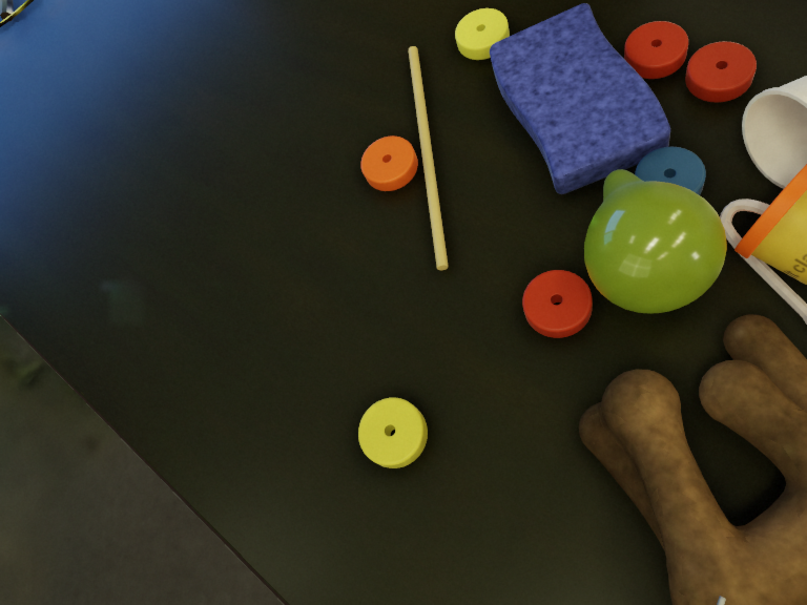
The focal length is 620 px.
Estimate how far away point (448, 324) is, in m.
0.334
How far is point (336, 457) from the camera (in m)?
0.322
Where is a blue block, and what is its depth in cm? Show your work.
Location: (571, 85)
Edges: (524, 127), (631, 67)
Size in pixels = √((631 - 524)² + (127 - 67)²) = 123 px
Real size ≈ 6.5 cm
Depth = focal length × real size / size in pixels = 620 × 6.5 / 123 = 32.8 cm
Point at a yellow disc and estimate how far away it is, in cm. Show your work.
Location: (468, 36)
Edges: (462, 53), (499, 11)
Size in pixels = √((499 - 462)² + (53 - 11)²) = 56 px
Real size ≈ 3.5 cm
Depth = focal length × real size / size in pixels = 620 × 3.5 / 56 = 38.8 cm
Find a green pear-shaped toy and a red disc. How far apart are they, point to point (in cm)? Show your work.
Green pear-shaped toy: pixel (660, 226), depth ≈ 26.0 cm
Red disc: pixel (543, 319), depth ≈ 30.8 cm
Gap in the image plane ≈ 5.5 cm
Depth gap = 30.8 - 26.0 = 4.8 cm
Total distance = √(gap in the image plane² + depth gap²) = √(5.5² + 4.8²) = 7.3 cm
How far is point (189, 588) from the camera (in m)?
1.075
